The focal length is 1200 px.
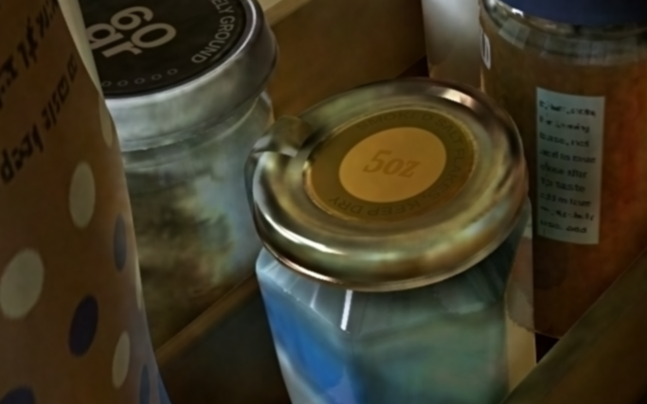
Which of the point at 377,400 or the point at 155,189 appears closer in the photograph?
the point at 377,400

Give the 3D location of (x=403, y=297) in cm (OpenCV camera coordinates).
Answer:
(1.4, 1.7, 20.8)

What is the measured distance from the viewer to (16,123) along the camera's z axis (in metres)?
0.087

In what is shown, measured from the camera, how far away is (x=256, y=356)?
25.9cm

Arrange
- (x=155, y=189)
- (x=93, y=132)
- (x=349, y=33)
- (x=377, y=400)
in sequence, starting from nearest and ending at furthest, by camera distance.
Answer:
1. (x=93, y=132)
2. (x=377, y=400)
3. (x=155, y=189)
4. (x=349, y=33)

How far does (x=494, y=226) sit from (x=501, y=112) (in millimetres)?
27

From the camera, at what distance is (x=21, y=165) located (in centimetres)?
8.8

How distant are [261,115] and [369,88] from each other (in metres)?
0.030

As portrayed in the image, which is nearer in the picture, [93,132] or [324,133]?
[93,132]

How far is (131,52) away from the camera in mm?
239

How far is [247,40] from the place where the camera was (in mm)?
237

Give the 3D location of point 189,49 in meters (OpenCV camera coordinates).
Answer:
(-0.026, -0.030, 0.237)

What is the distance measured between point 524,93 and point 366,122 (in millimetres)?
35

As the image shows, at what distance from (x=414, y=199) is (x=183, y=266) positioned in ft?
0.210

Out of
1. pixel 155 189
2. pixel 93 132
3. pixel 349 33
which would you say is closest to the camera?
pixel 93 132

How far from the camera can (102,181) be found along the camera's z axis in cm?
10.3

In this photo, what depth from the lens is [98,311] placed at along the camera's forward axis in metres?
0.103

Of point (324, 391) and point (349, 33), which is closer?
point (324, 391)

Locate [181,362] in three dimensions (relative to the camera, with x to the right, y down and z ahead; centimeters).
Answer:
(-2.8, 3.2, 24.0)

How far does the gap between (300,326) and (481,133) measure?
0.049 meters

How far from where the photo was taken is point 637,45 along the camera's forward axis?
22.6 centimetres

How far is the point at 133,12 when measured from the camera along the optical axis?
0.822 feet

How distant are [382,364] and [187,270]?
0.057 m
